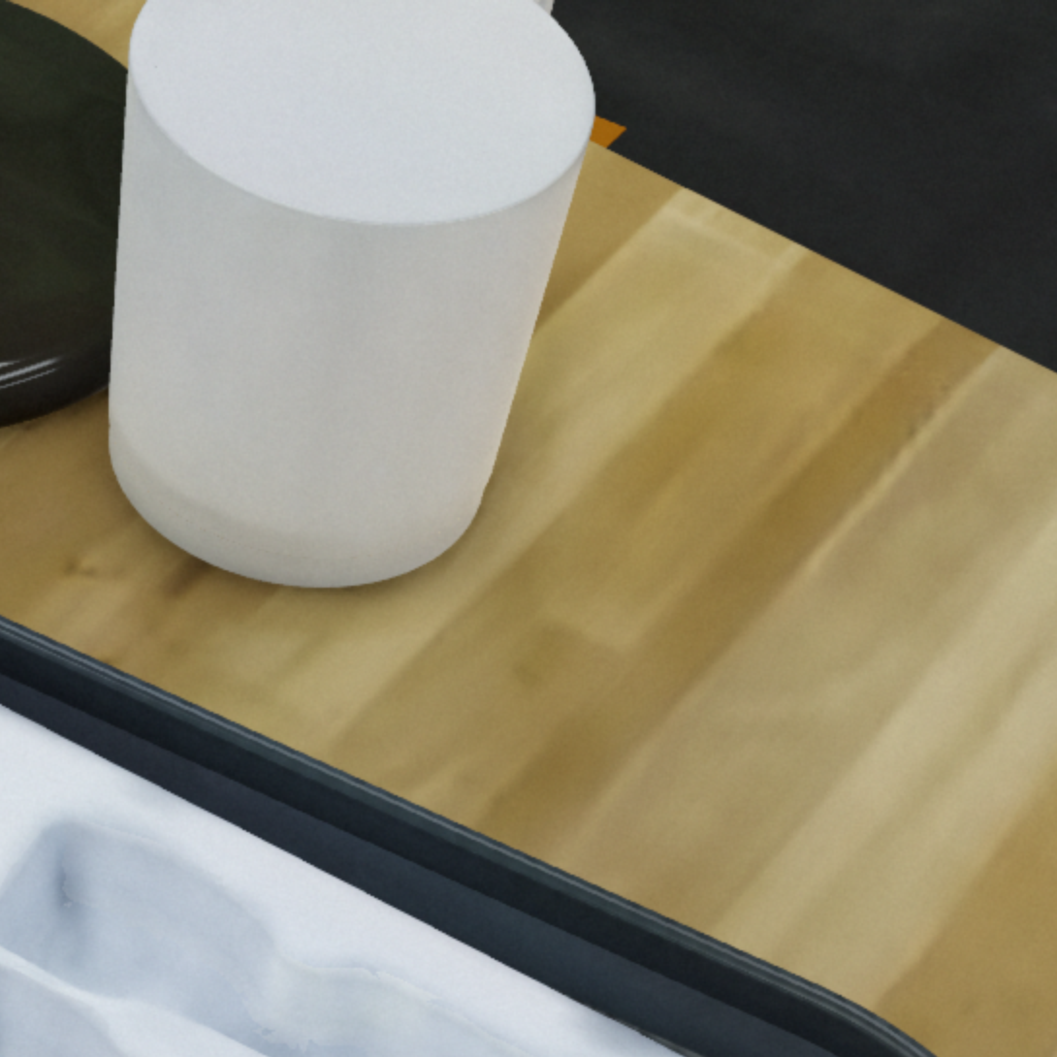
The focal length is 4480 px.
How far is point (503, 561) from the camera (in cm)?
74.4
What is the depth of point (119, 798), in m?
0.473
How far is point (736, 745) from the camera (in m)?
0.721
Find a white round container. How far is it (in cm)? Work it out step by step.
Location: (394, 163)
Edges: (116, 275), (542, 300)
Size in the image = √((542 − 116)² + (300 − 275)²) = 427 px
Physical size ≈ 6.8 cm
Distance = focal length × physical size ÷ size in the image = 4480 × 6.8 ÷ 427 = 71.3 cm
